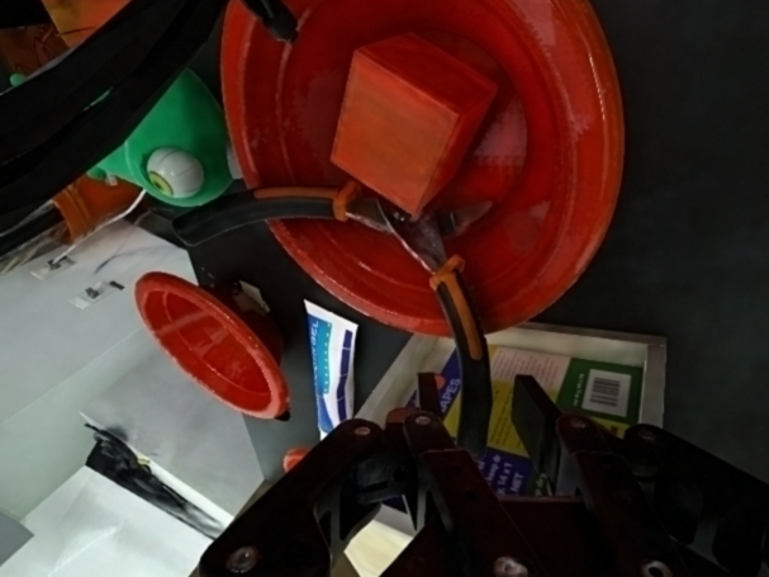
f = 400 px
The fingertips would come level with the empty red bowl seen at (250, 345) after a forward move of 15 centimeters.
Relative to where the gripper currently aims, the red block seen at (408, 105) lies 3 centimeters left and 11 centimeters up.
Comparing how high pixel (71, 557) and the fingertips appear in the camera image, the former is lower.
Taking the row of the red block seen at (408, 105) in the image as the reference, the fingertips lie below it.
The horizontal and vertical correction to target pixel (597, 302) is 8 centimeters right and 3 centimeters up.
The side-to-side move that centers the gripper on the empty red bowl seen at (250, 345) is 15 centimeters left.
